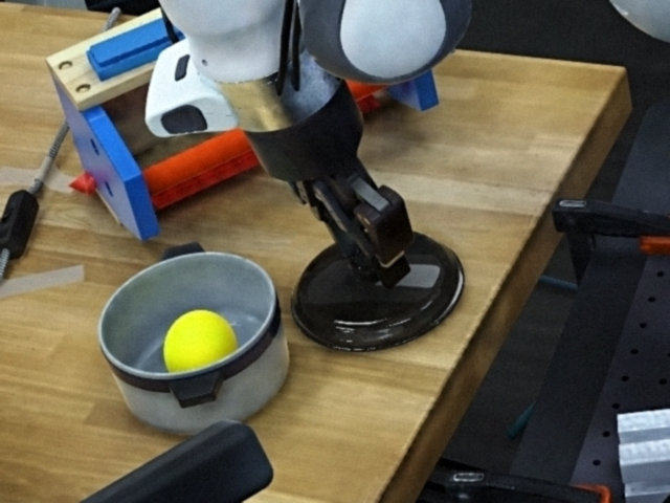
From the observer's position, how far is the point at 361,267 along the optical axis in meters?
1.738

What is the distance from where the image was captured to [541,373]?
2.787 metres

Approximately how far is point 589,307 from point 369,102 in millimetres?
309

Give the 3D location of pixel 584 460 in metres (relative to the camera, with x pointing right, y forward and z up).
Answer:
(0.158, 1.585, -0.132)

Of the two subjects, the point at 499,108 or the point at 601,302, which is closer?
the point at 601,302

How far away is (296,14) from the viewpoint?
150.4cm

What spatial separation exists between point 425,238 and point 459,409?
137mm

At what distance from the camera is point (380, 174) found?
6.143ft

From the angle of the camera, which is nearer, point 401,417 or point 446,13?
point 446,13

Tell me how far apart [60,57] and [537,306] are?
1.124 m

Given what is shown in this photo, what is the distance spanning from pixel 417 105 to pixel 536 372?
0.967 meters

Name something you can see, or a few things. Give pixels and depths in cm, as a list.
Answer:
- black lamp cord switch (23, 211): 189.8 cm

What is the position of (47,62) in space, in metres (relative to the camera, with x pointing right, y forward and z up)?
(-0.213, 1.858, 0.140)

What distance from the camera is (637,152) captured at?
1819 mm

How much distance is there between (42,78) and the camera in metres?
2.063

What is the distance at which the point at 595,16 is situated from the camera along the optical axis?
328.1cm

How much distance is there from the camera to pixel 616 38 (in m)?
3.235

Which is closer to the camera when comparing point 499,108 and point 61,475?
point 61,475
